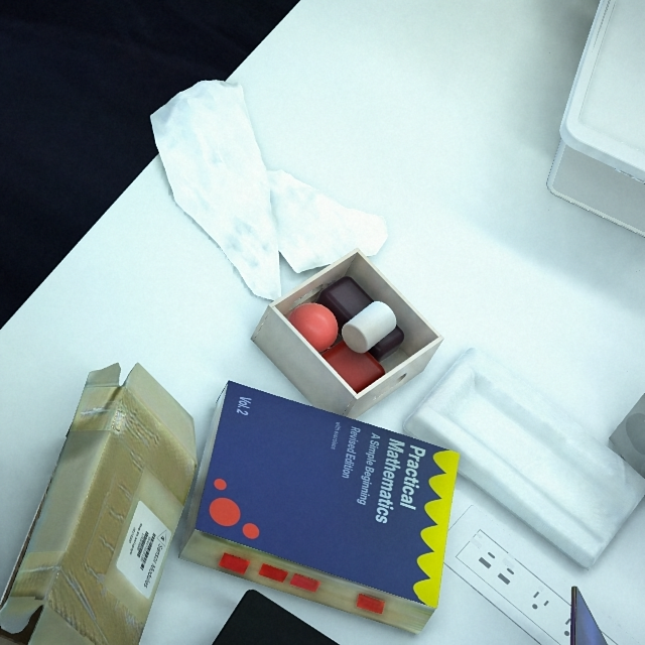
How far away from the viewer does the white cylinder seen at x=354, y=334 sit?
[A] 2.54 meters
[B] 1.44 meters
[A] 2.54 meters
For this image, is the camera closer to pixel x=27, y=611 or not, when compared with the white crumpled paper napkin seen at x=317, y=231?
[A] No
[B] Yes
[B] Yes
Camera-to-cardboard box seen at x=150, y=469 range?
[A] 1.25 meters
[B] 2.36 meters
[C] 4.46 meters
[B] 2.36 meters
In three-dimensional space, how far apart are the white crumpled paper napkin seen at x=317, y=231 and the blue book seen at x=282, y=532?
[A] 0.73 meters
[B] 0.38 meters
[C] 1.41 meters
[B] 0.38 meters
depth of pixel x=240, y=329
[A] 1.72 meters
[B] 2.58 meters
[B] 2.58 meters
